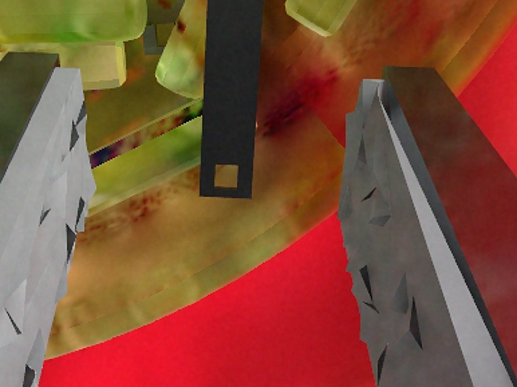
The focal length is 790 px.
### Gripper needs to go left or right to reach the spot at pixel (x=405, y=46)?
Confirmed: right.

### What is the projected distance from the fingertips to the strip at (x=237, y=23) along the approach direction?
Roughly 1.6 inches ahead of the tips.

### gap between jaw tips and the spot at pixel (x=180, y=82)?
The spot at pixel (x=180, y=82) is 2.1 inches away.

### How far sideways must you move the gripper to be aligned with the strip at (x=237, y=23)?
Approximately 0.1 inches to the right.

